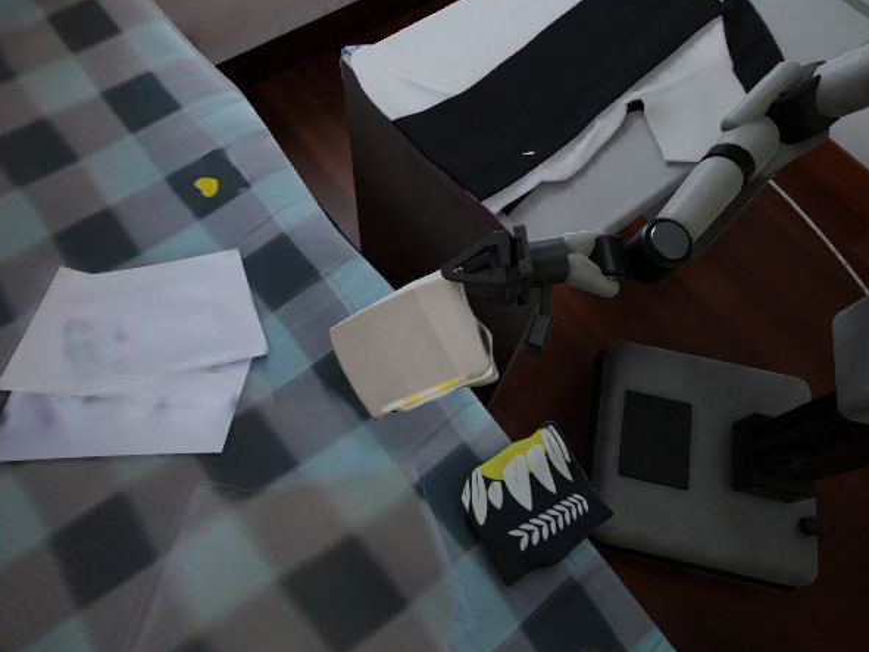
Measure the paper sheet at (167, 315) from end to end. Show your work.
Actual size ≈ 28.3 cm
Opposite edges: (64, 337), (252, 298)
Size in pixels = √((252 - 64)² + (337 - 298)²) = 192 px
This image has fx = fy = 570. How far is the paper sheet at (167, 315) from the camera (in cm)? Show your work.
Depth = focal length × actual size / size in pixels = 570 × 28.3 / 192 = 84.0 cm
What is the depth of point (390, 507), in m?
0.760
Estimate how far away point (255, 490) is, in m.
0.758
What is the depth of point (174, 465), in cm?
75.9
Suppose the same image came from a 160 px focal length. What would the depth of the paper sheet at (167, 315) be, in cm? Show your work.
Depth = focal length × actual size / size in pixels = 160 × 28.3 / 192 = 23.6 cm
